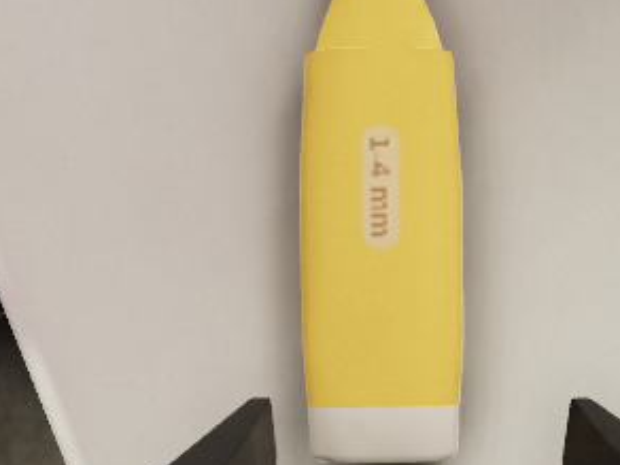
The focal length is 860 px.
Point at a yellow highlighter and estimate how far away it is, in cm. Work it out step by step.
Location: (357, 393)
Endpoints: (299, 161), (460, 161)
Apparent size = 460 − 299 = 161 px
Real size ≈ 2.7 cm
Depth = focal length × real size / apparent size = 860 × 2.7 / 161 = 14.4 cm
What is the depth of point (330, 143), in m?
0.143
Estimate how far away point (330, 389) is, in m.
0.144
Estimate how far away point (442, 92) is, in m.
0.144
